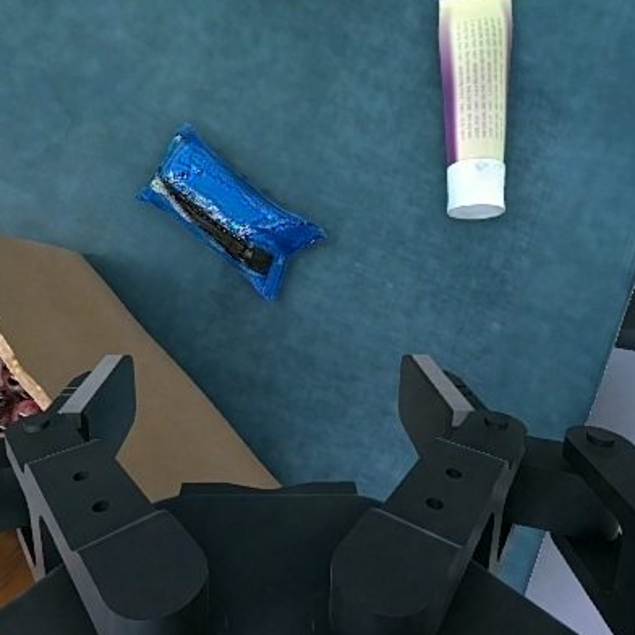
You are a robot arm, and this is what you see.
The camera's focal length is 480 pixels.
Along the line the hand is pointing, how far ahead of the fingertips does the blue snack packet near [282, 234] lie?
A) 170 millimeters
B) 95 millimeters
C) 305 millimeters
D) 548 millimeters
A) 170 millimeters
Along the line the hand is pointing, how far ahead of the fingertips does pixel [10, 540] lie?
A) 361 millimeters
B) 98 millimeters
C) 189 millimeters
B) 98 millimeters
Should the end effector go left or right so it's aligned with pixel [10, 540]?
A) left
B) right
A) left
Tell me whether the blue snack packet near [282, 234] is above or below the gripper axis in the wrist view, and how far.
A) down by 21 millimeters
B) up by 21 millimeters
B) up by 21 millimeters
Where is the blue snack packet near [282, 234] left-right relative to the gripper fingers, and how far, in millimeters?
Right by 10 millimeters.
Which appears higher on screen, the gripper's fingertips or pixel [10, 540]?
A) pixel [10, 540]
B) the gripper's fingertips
B) the gripper's fingertips
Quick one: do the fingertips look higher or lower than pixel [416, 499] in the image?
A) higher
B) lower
A) higher
